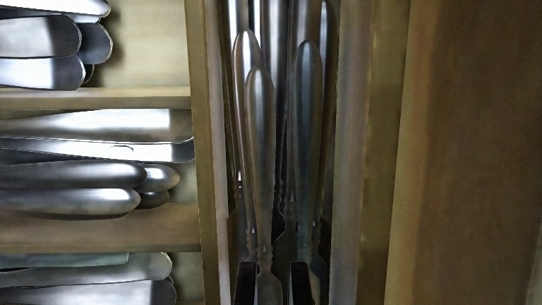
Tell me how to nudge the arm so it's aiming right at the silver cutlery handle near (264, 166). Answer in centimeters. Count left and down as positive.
[0.4, -3.3]
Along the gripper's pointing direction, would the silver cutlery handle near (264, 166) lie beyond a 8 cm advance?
no
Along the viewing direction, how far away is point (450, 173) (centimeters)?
14.7
